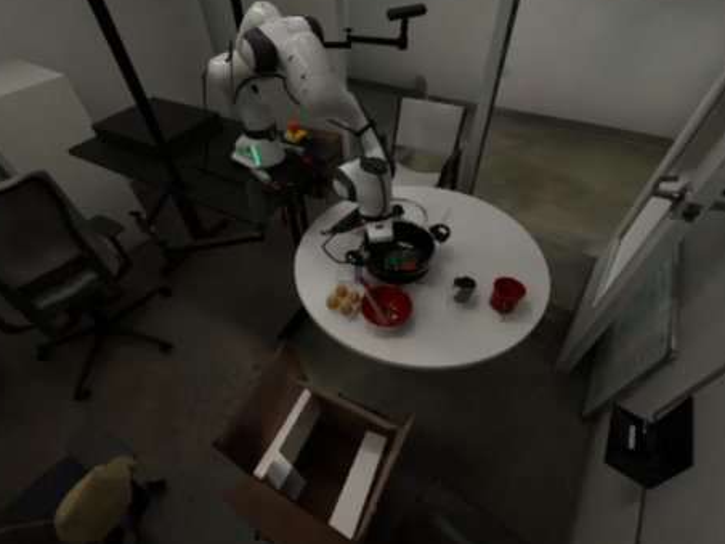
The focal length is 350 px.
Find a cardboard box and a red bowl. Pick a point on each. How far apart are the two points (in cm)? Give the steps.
Cardboard box: pixel (273, 430), depth ≈ 84.4 cm
Red bowl: pixel (390, 296), depth ≈ 114.9 cm
Offset across the image ≈ 44.1 cm
Depth offset = 114.9 - 84.4 = 30.5 cm
Total distance = √(offset across the image² + depth offset²) = √(44.1² + 30.5²) = 53.6 cm
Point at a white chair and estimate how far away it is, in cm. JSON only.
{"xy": [437, 121], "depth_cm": 220.0}
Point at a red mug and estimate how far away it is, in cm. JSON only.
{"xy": [499, 297], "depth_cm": 106.5}
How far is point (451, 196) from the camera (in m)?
1.540
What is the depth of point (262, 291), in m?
2.148
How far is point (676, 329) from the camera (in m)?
1.158
